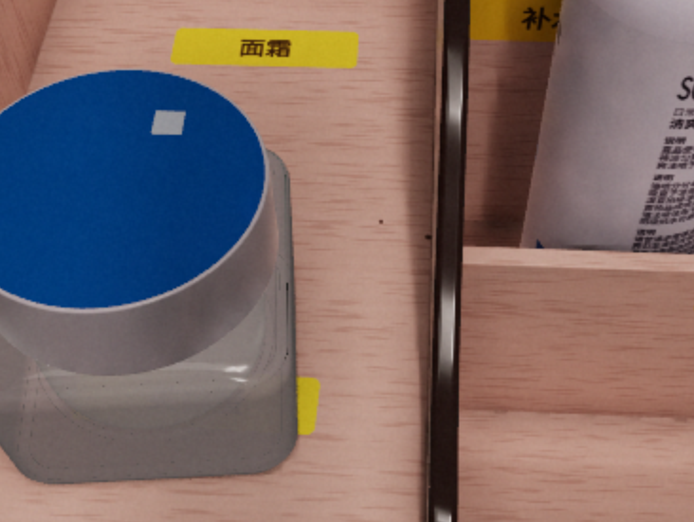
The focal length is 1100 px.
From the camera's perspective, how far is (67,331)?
0.174 meters

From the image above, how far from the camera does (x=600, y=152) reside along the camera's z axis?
216 mm

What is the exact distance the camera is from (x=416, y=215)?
0.253 metres

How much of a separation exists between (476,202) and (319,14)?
66mm

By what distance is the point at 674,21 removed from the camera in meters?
0.185

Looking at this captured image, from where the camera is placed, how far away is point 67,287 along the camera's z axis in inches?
6.74

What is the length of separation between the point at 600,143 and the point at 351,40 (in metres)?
0.096

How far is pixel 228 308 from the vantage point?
0.183 metres

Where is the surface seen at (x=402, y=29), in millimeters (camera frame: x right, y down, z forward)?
(15, -61, 291)

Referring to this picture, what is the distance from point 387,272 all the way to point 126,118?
7.5 cm

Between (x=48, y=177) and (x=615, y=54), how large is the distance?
0.101 m

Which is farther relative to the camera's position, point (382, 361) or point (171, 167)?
point (382, 361)

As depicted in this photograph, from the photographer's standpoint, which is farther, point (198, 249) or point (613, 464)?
point (613, 464)

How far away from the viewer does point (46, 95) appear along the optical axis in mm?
197

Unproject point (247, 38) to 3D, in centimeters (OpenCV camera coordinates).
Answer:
(-2.6, -5.8, 29.0)

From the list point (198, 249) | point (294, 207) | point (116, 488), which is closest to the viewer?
point (198, 249)

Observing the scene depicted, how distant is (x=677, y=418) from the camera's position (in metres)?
0.266
